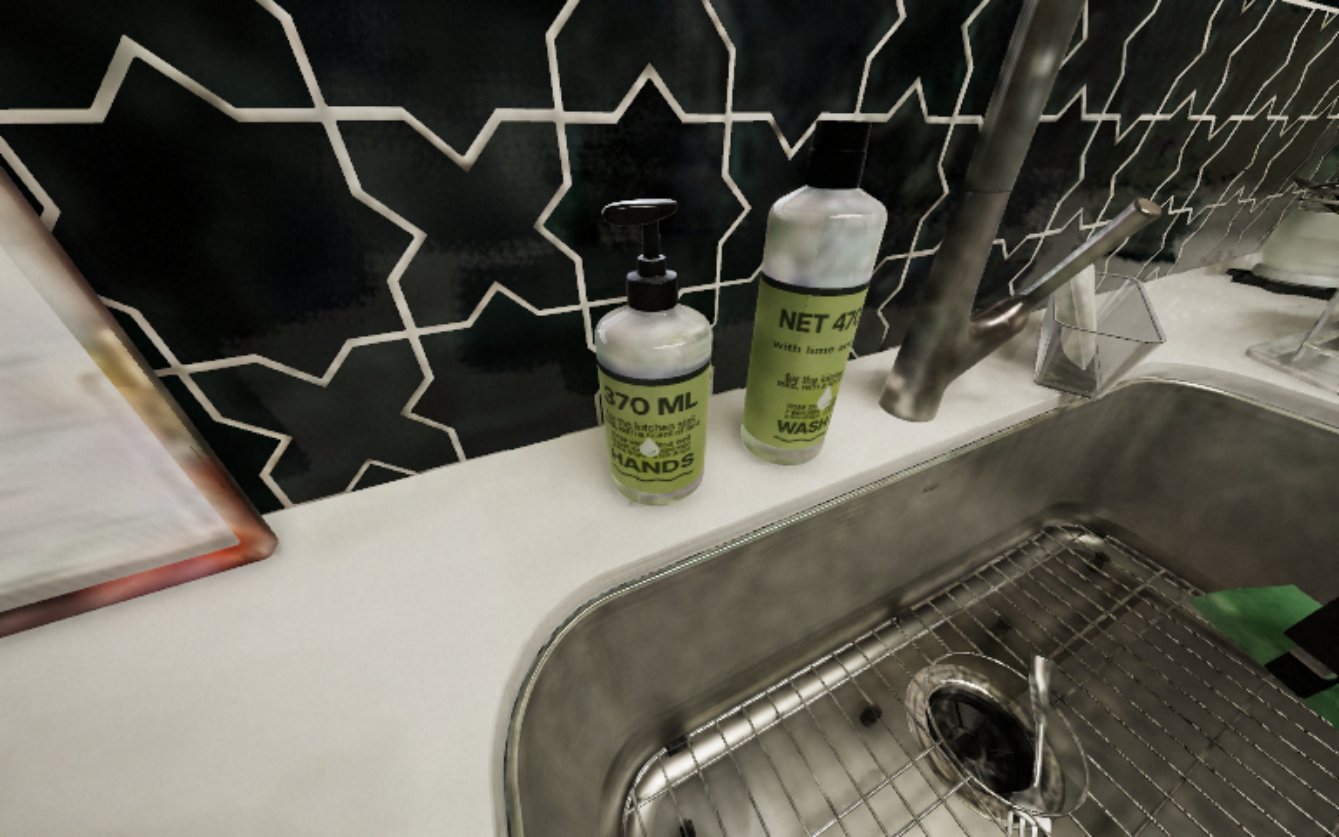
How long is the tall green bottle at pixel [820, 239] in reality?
6.8 in.

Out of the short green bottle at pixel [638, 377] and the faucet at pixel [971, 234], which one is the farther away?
The faucet.

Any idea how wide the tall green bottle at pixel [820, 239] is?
2.4 in.

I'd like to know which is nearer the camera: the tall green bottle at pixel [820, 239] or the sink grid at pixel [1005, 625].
The tall green bottle.

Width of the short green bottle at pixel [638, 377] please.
2.5 in.

